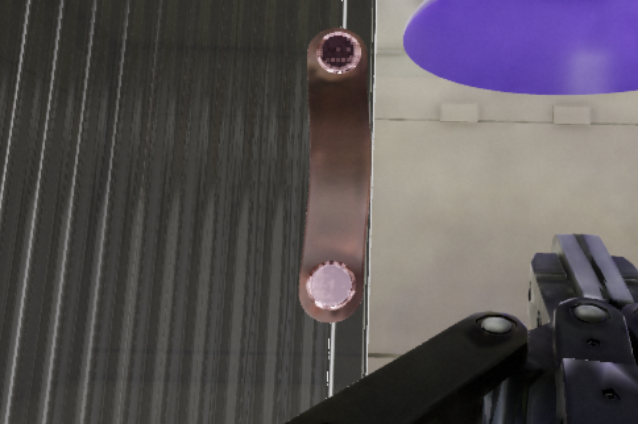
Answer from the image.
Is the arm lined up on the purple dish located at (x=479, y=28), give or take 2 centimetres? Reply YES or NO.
NO
